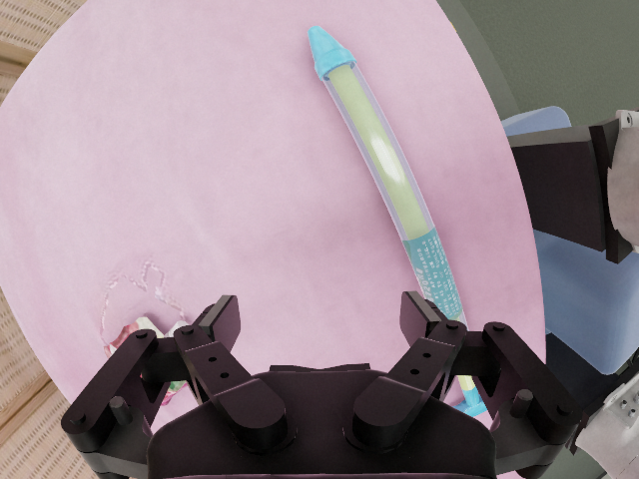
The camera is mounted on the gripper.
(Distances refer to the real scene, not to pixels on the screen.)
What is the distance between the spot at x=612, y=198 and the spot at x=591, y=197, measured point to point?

35 millimetres

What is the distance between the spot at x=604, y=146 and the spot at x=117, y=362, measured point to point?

420 millimetres

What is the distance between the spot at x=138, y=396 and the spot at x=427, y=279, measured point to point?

199 millimetres

